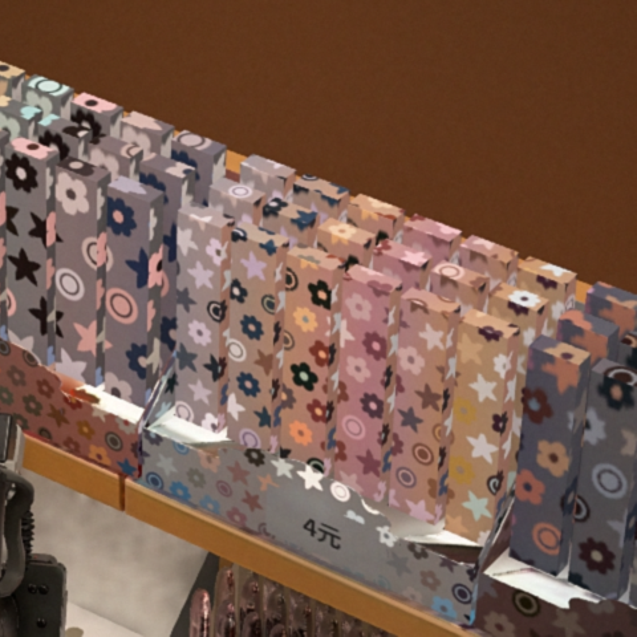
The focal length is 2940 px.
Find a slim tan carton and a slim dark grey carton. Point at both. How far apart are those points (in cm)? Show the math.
Slim tan carton: at (494, 392), depth ≈ 150.7 cm
Slim dark grey carton: at (133, 356), depth ≈ 164.5 cm
Difference across the image ≈ 18.9 cm
Depth difference = 164.5 - 150.7 = 13.8 cm
Straight-line distance = sqrt(difference across the image^2 + depth difference^2) = sqrt(18.9^2 + 13.8^2) = 23.4 cm
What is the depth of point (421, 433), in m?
1.550
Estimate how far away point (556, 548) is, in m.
1.530
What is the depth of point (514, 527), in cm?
154.0
